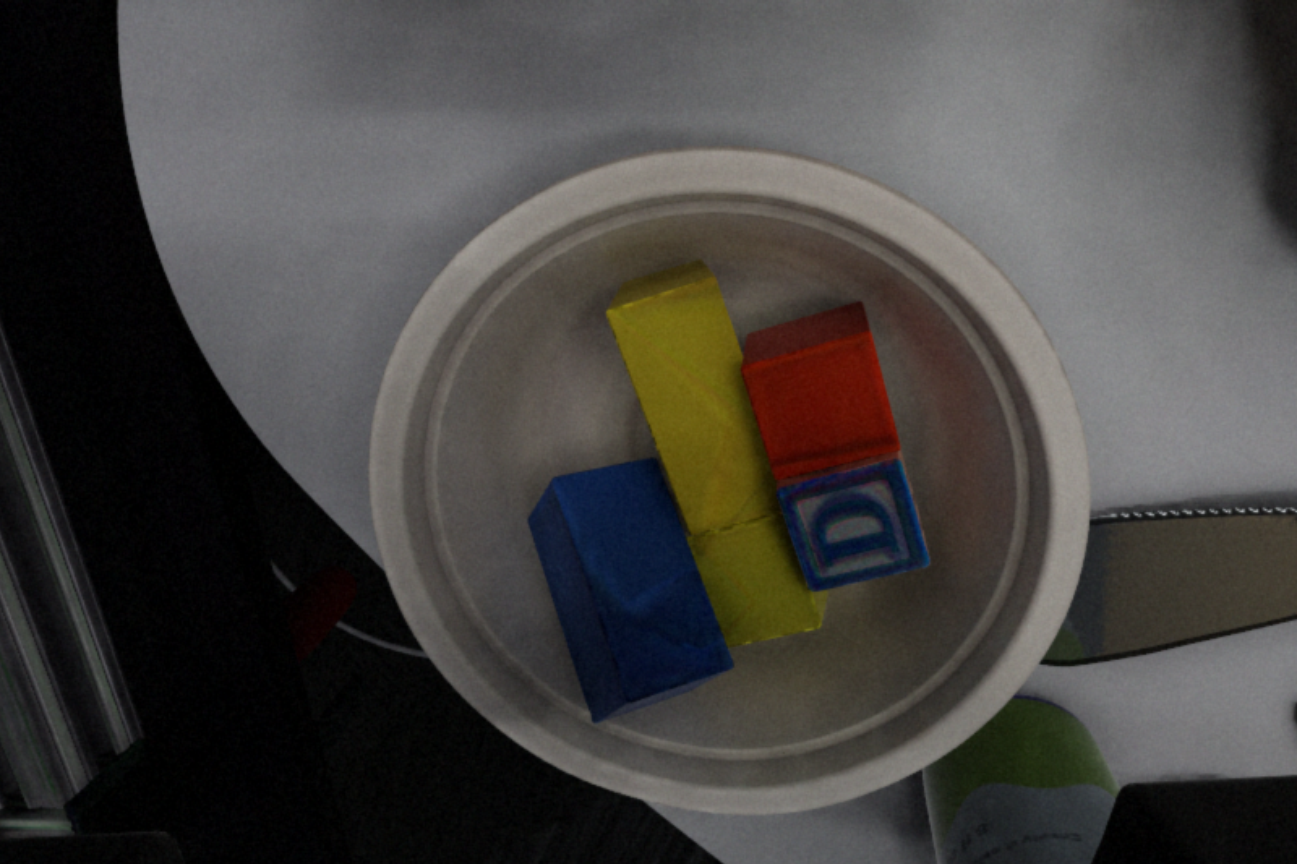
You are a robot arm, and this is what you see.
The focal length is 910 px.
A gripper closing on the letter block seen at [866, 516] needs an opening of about 3 centimetres.
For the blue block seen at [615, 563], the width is 4 centimetres.
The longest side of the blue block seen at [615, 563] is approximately 6 centimetres.
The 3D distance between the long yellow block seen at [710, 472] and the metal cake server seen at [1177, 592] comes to 13 centimetres.
